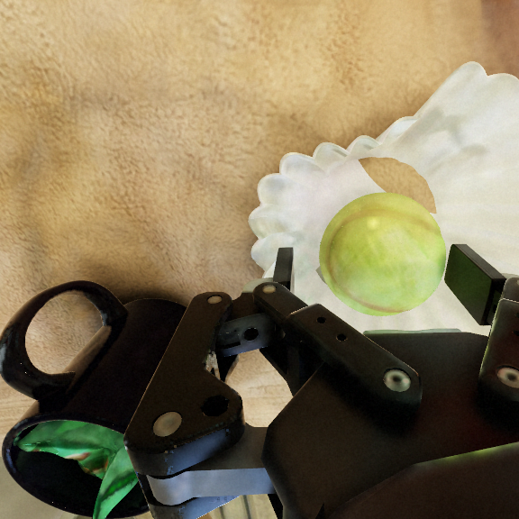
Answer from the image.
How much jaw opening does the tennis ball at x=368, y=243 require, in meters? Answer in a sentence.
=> Side to side, the width of the tennis ball at x=368, y=243 is about 0.059 meters.
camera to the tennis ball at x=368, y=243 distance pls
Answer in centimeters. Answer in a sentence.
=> From where the picture was taken, the tennis ball at x=368, y=243 is about 14.5 centimeters away.
